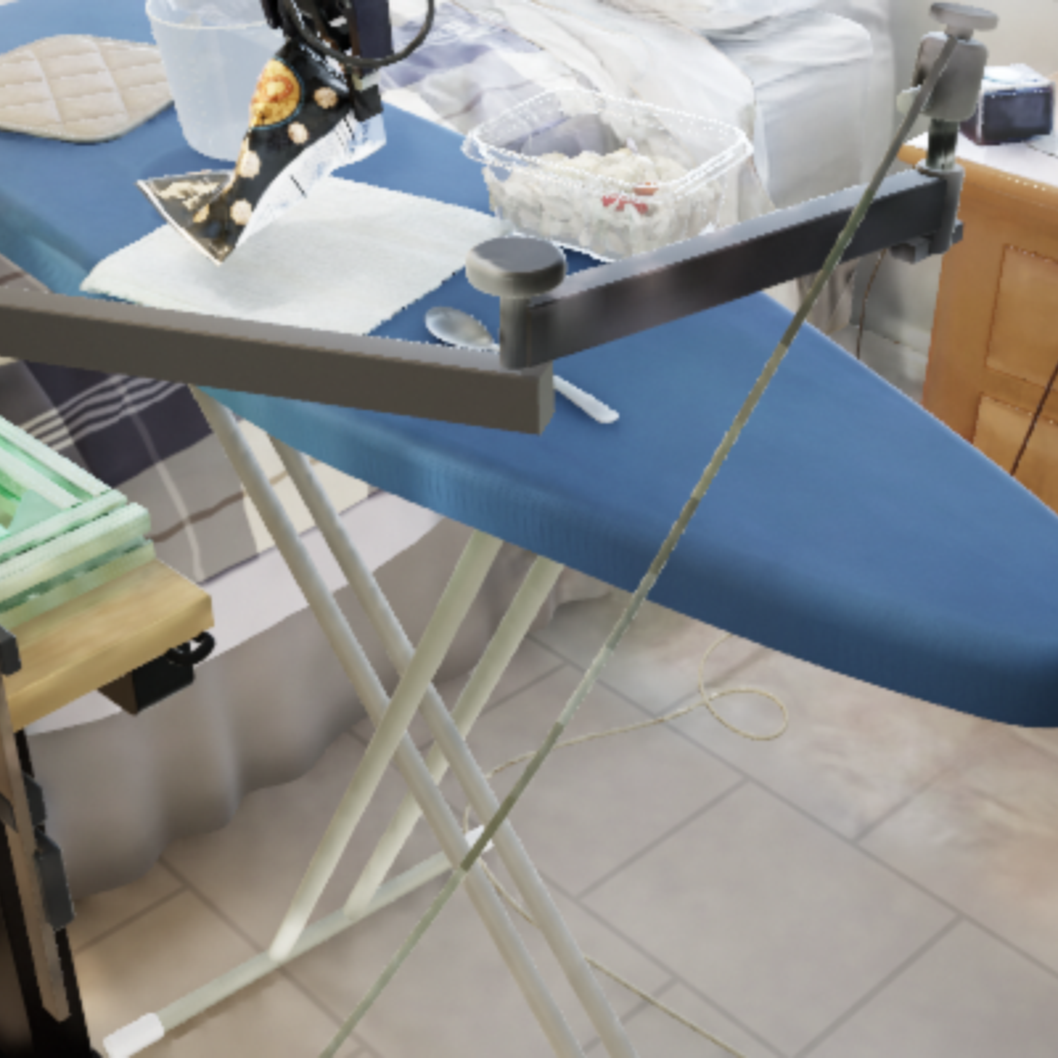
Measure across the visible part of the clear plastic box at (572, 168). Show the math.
True span ≈ 19.3 cm
Edge pixels: (462, 141), (722, 205)
Span in pixels = √((722 - 462)² + (205 - 141)²) = 268 px
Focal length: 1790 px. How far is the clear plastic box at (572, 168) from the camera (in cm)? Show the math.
Depth = focal length × true span / span in pixels = 1790 × 19.3 / 268 = 128.9 cm
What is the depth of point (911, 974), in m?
1.933
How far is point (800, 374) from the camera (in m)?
1.150
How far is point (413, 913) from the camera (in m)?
1.993
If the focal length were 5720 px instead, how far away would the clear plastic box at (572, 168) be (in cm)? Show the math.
Depth = focal length × true span / span in pixels = 5720 × 19.3 / 268 = 411.9 cm
